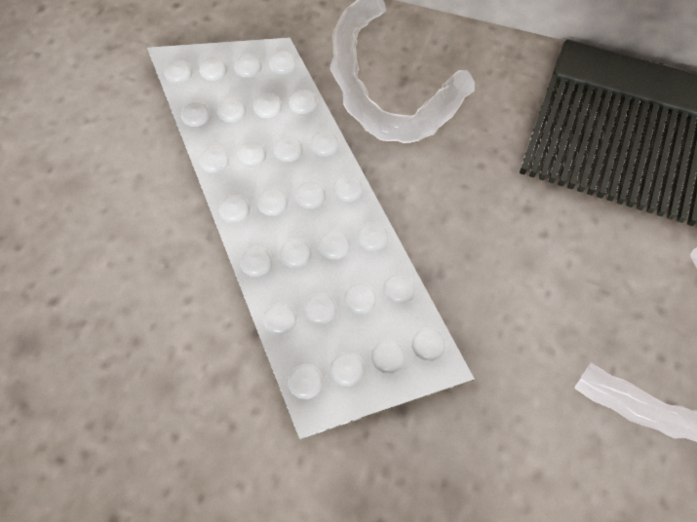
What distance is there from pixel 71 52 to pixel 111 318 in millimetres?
110

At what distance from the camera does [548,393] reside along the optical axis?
0.647 feet

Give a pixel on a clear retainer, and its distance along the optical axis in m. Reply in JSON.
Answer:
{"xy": [346, 52], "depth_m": 0.244}

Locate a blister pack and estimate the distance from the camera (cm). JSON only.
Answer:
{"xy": [293, 275], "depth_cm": 21.1}

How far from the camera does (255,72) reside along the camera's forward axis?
0.807 feet

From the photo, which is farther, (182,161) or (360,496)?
(182,161)

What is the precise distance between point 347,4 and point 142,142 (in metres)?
0.095

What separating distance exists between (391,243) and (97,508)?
110 mm

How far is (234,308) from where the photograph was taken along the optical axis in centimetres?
21.0

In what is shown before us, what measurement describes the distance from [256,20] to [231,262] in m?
0.103

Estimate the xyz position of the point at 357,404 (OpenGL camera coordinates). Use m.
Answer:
(0.002, -0.039, -0.193)

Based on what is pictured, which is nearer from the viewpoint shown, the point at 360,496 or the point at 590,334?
the point at 360,496

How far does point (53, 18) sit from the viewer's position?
26.5 centimetres

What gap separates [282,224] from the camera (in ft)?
0.720

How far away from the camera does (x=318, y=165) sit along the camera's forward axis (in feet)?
0.754

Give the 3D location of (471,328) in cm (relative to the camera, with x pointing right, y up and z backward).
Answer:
(3.6, -2.0, -20.6)

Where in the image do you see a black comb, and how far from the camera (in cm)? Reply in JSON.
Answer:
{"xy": [647, 77], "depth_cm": 24.3}

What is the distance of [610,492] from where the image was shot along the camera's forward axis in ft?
0.606

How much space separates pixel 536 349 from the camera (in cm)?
20.3
